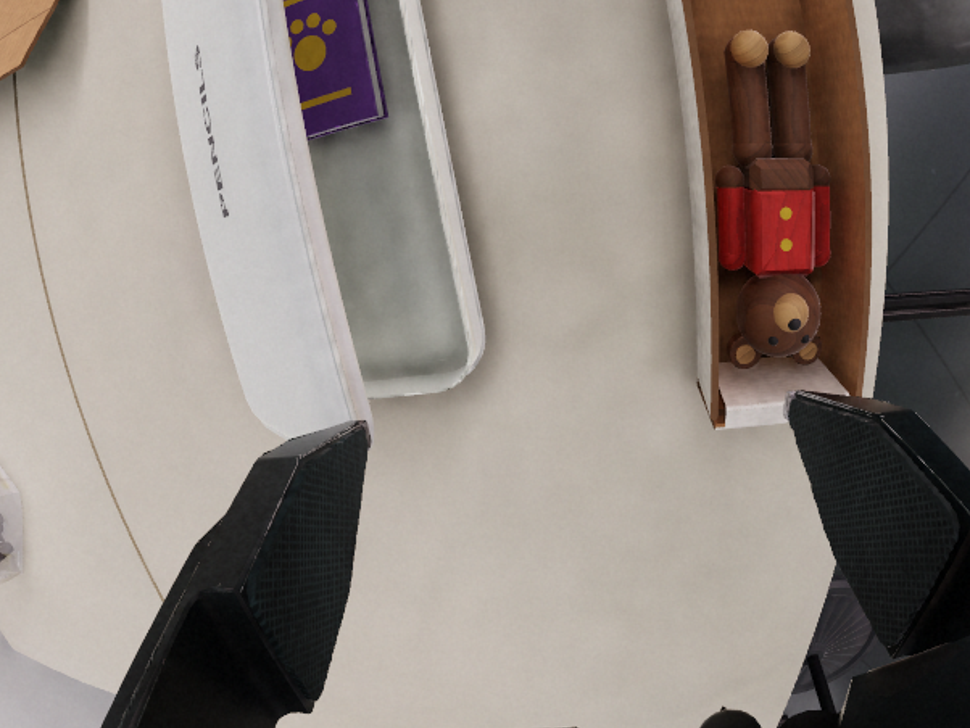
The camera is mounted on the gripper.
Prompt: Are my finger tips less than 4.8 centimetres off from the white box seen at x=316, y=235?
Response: no

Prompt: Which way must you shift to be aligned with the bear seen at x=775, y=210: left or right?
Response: right

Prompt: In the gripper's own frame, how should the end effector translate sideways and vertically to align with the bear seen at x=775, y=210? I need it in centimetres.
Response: right 6.9 centimetres, then up 2.8 centimetres

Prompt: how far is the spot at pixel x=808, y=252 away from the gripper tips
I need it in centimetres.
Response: roughly 10.8 centimetres

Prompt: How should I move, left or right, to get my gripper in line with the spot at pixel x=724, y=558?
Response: right

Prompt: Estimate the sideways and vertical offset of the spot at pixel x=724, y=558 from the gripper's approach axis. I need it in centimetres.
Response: right 8.6 centimetres, then down 12.9 centimetres

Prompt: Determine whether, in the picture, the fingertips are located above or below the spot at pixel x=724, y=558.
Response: above

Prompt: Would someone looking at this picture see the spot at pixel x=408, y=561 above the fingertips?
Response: no

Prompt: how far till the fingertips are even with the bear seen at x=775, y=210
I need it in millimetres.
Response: roughly 72 millimetres

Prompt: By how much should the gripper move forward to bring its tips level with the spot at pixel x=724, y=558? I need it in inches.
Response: roughly 3.1 inches

